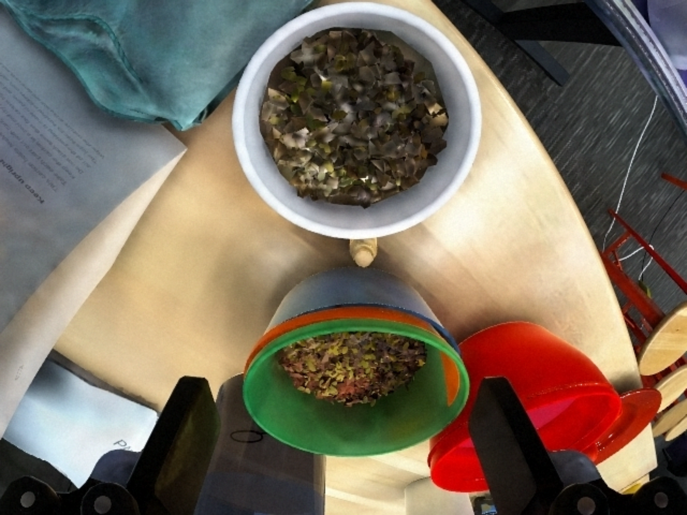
**Between the small white bowl near (x=449, y=60) and the stool near (x=658, y=341), what's closest to the camera?**
The small white bowl.

**The point at (x=250, y=371) — depth (mm)?**
154 mm.

**If I'm looking through this camera, how far away is the point at (x=653, y=147) (mm)?**
1045 mm.

**Tell me by how much the point at (x=156, y=394) is farther from the camera than the point at (x=282, y=178). I need it in mm.**
142 mm.

